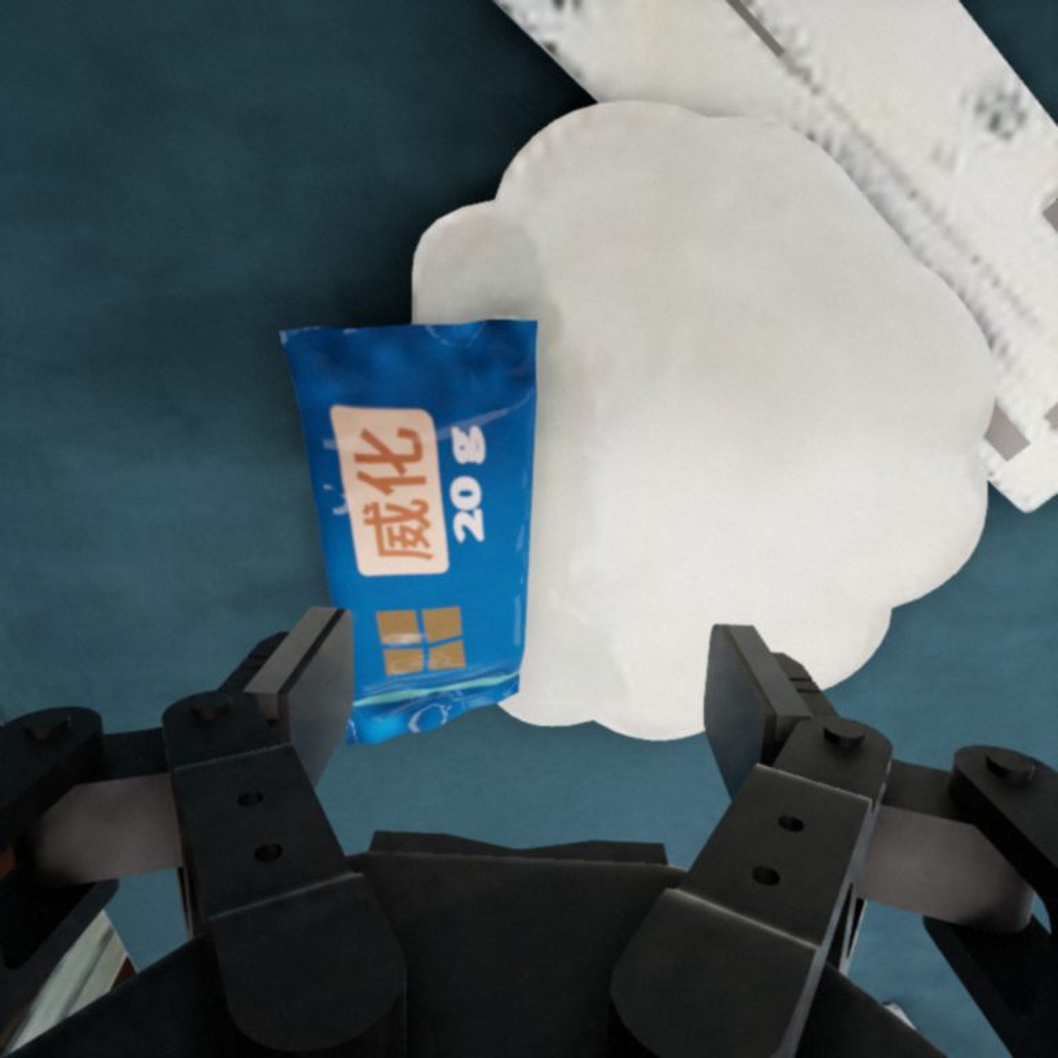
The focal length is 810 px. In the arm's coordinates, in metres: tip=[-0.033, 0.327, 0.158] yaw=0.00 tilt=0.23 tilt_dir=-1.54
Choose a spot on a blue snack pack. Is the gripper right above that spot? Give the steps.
Blue snack pack: at (438, 637)
Spot straight below the gripper: (536, 499)
Error right in the image: about -0.024 m
Error up in the image: about -0.029 m
Image right, in the arm's axes = (cos(yaw), sin(yaw)) = (cos(0.00), sin(0.00)) = (1.000, 0.000)
Image up, in the arm's axes = (-sin(yaw), cos(yaw)) = (0.000, 1.000)
Move = error right * image right + error up * image up = -0.024 * (1.000, 0.000) + (-0.029) * (0.000, 1.000) = (-0.024, -0.029) m
Goal = tip + move = (-0.033, 0.327) + (-0.024, -0.029) = (-0.057, 0.298) m
Length of the move = sqrt((-0.024)^2 + (-0.029)^2) = 0.038 m
Lined up (within 0.02 m)? 0.038 >= 0.02, so no
